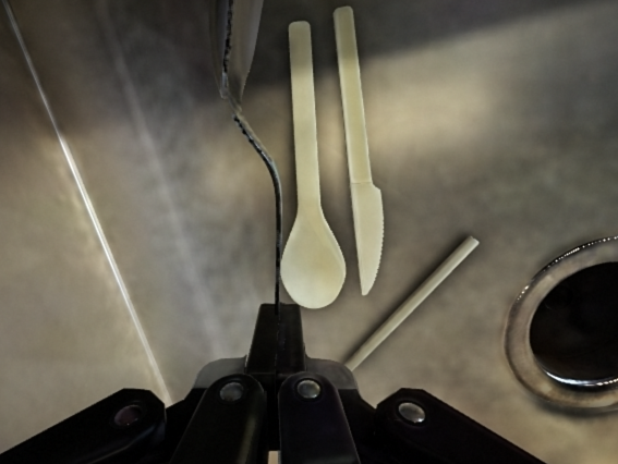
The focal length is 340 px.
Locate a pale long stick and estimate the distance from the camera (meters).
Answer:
(356, 361), 0.207 meters

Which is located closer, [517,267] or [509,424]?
[517,267]

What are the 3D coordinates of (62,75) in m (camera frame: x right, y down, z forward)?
(-0.125, -0.079, 0.164)

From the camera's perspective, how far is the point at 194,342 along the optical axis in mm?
208

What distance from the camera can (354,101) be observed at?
0.169 meters

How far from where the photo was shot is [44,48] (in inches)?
6.32

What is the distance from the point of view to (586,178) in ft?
0.609

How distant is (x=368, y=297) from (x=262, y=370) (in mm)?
137

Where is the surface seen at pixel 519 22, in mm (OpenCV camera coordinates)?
(97, -97, 163)

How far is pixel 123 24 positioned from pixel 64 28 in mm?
29

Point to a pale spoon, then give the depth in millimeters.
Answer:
(302,270), 194 millimeters

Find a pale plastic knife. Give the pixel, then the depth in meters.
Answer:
(366, 202), 0.183 meters

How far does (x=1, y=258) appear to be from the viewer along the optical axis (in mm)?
126

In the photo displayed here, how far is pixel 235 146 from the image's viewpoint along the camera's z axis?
176 mm

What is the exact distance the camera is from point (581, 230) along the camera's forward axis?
19.4cm

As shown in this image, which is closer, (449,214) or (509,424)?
(449,214)

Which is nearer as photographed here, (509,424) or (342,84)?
(342,84)

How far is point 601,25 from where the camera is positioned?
165mm

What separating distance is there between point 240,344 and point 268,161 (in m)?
0.160

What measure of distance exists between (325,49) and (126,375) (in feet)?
0.670
